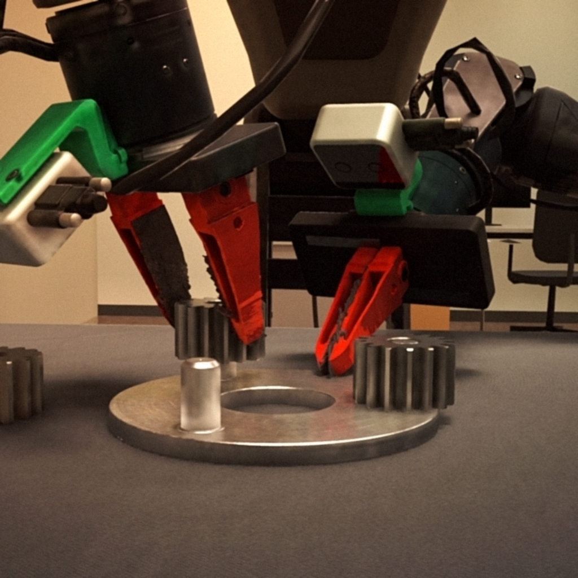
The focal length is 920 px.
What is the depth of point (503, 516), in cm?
27.2
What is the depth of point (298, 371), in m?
0.45
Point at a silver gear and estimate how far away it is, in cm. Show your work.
Pixel: (421, 383)
Endpoints: (353, 372), (454, 373)
Size in pixels = sqrt((454 - 353)**2 + (373 - 372)**2) = 101 px
True size ~ 4.2 cm
Depth = focal length * true size / size in pixels = 920 * 4.2 / 101 = 38.3 cm
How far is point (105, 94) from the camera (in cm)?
36.5
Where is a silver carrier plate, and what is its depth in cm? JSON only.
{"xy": [175, 427], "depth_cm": 34.0}
